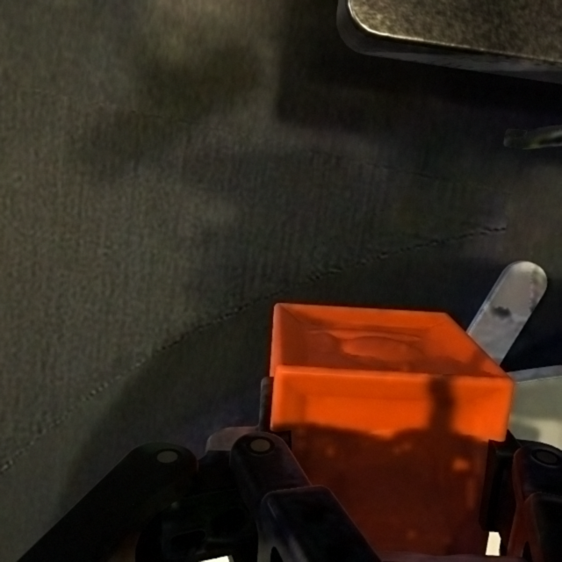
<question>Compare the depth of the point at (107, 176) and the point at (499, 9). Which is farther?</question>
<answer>the point at (107, 176)</answer>
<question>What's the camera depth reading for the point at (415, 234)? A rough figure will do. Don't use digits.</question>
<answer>one hundred three centimetres</answer>
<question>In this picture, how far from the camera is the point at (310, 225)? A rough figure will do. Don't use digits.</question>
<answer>one hundred three centimetres</answer>
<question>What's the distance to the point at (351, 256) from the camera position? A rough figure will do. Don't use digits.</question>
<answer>one hundred four centimetres</answer>
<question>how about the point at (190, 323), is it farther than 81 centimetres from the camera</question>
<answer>yes</answer>
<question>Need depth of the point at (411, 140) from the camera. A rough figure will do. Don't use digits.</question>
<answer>one hundred centimetres</answer>
